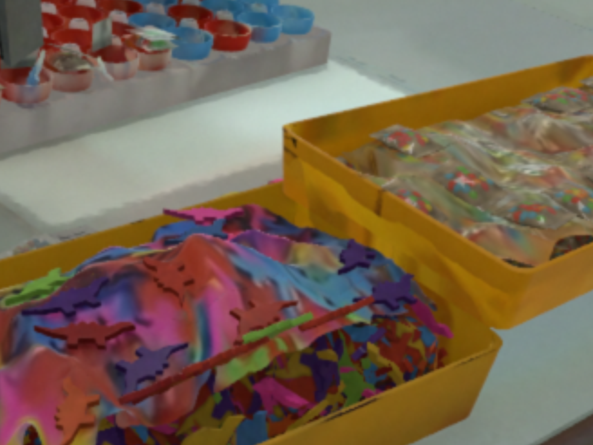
* **which farther the green dinosaur at column 55, row 279 vs the blue capsule at column 293, row 15:** blue capsule
* **distance the green dinosaur at column 55, row 279 to the plastic capsule holder at column 250, row 62 (cm):** 34.0
* **the plastic capsule holder at column 250, row 62 depth (from camera) (cm):** 80.9
